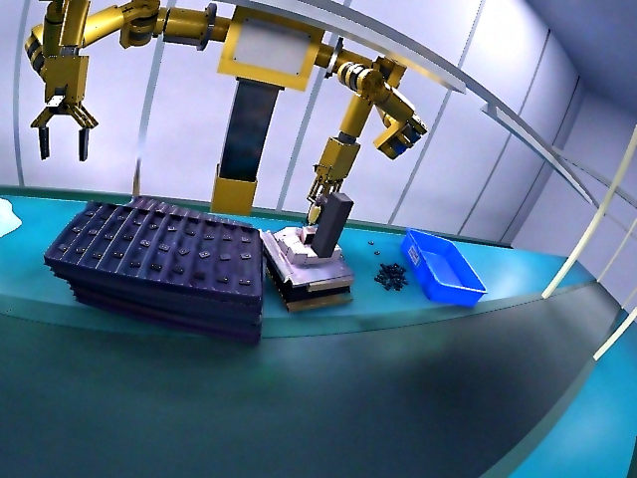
Q: what is distance of the blue parts bin near (436,254) to the camera
A: 1034 millimetres
Q: what is distance of the gray assembly machine near (308,266) to the camera
A: 599 millimetres
Q: what is distance of point (378,359) to the camera
A: 539 millimetres
Q: what is distance of point (539,448) to the camera
A: 386 millimetres
Q: what is distance of the stacked tray near (161,315) to the camera
A: 416 millimetres
Q: what is distance of point (239,435) to the camera
A: 333 millimetres
